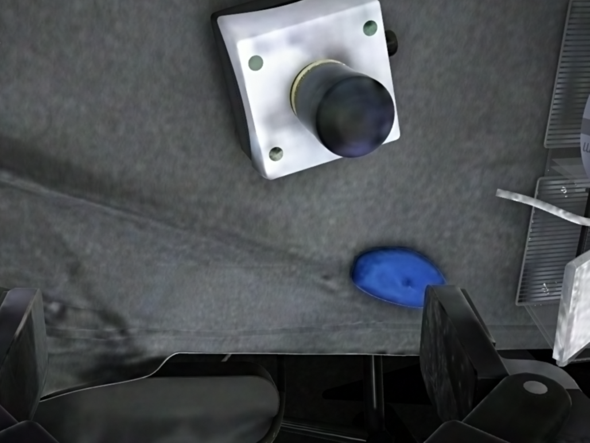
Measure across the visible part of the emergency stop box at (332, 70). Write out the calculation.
Actual size ≈ 9.2 cm
Endpoints: (229, 97), (394, 55)
Apparent size = √((394 − 229)² + (97 − 55)²) = 170 px
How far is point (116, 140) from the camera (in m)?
0.45
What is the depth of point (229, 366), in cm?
53.8
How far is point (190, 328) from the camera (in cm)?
50.4
